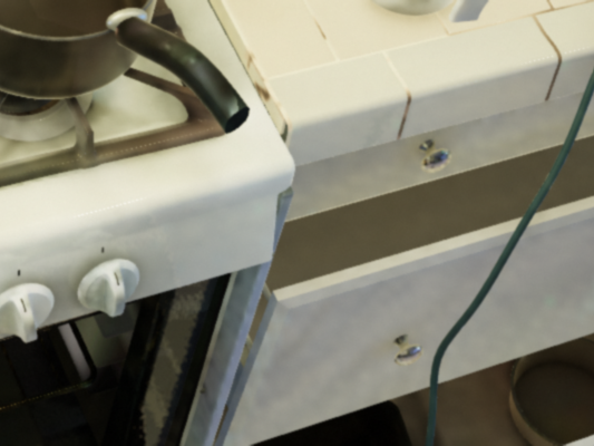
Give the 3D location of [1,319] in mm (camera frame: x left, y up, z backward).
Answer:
(236, -77, -1702)

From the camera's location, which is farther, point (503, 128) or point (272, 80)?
point (503, 128)

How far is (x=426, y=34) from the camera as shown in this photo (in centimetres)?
186.2

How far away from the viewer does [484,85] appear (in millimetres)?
1853

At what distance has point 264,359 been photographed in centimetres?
202.2

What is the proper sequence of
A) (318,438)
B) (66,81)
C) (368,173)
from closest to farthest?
(66,81) < (368,173) < (318,438)

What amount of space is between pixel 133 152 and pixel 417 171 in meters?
0.363

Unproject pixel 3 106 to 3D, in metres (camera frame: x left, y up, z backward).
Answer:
(0.240, 0.096, -1.745)

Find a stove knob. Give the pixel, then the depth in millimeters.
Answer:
(22, 301), 1688 millimeters

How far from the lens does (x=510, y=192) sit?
2353 mm

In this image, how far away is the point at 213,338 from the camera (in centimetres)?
200.7

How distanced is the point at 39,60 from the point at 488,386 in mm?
1047

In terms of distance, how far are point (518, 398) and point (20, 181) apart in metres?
1.013

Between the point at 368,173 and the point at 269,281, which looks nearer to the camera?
the point at 368,173

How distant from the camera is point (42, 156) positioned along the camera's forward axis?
1.715 meters

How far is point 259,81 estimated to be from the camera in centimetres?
180.6

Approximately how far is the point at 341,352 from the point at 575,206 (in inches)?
10.61

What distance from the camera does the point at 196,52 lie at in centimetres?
159.9
